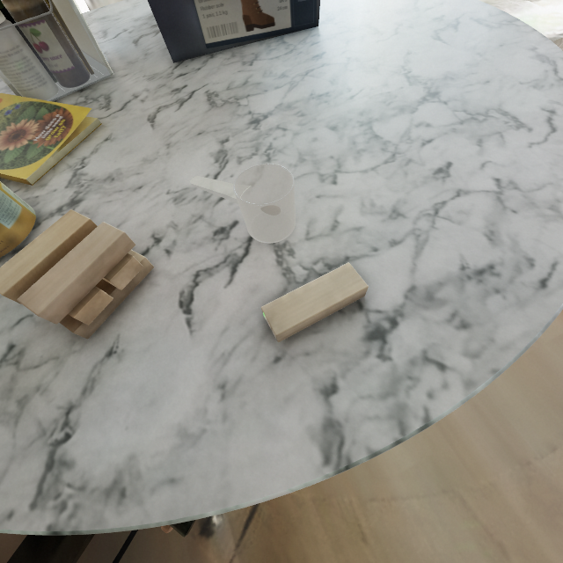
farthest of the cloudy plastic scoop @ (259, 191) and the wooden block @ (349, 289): The cloudy plastic scoop.
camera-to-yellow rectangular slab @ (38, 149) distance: 13 in.
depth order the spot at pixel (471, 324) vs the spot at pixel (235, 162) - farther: The spot at pixel (235, 162).
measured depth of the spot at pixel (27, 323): 9 in.
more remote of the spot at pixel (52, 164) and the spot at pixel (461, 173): The spot at pixel (52, 164).
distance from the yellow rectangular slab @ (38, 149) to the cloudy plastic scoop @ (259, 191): 12 in.
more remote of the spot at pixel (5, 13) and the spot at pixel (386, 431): The spot at pixel (5, 13).
